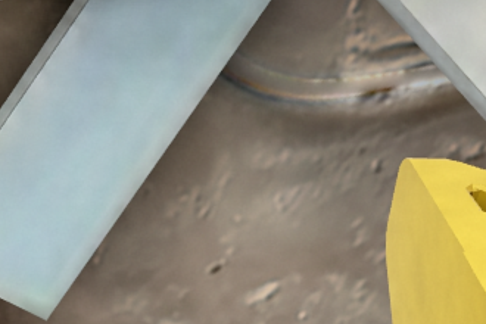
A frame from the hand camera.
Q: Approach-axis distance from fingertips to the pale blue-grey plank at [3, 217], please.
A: Roughly 0.118 meters
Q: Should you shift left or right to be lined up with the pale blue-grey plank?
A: Left
